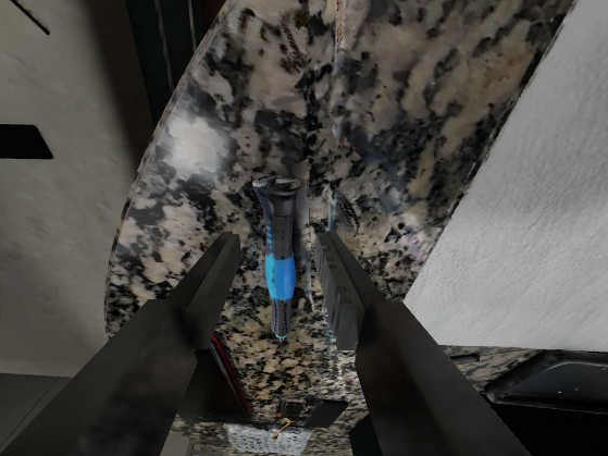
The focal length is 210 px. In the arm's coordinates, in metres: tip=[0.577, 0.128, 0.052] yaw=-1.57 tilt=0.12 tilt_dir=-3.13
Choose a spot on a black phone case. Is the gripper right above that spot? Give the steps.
Black phone case: pixel (602, 393)
Going straight down, the gripper lands at: (278, 239)
Error right in the image: about 0.280 m
Error up in the image: about -0.159 m
Image right, in the arm's axes = (cos(yaw), sin(yaw)) = (cos(-1.57), sin(-1.57)) = (0.001, -1.000)
Image up, in the arm's axes = (-sin(yaw), cos(yaw)) = (1.000, 0.001)
Move = error right * image right + error up * image up = 0.280 * (0.001, -1.000) + (-0.159) * (1.000, 0.001) = (-0.159, -0.280) m
New position = tip + move = (0.577, 0.128) + (-0.159, -0.280) = (0.418, -0.152) m
Distance to move = sqrt((-0.159)^2 + (-0.280)^2) = 0.322 m
Lined up (within 0.02 m)? 0.322 >= 0.02, so no
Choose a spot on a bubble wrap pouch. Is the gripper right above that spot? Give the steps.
Bubble wrap pouch: pixel (246, 441)
Going straight down, the gripper lands at: (278, 239)
Error right in the image: about -0.043 m
Error up in the image: about -0.292 m
Image right, in the arm's axes = (cos(yaw), sin(yaw)) = (cos(-1.57), sin(-1.57)) = (0.001, -1.000)
Image up, in the arm's axes = (-sin(yaw), cos(yaw)) = (1.000, 0.001)
Move = error right * image right + error up * image up = -0.043 * (0.001, -1.000) + (-0.292) * (1.000, 0.001) = (-0.292, 0.043) m
New position = tip + move = (0.577, 0.128) + (-0.292, 0.043) = (0.285, 0.171) m
Distance to move = sqrt((-0.292)^2 + 0.043^2) = 0.295 m
Lined up (within 0.02 m)? 0.295 >= 0.02, so no
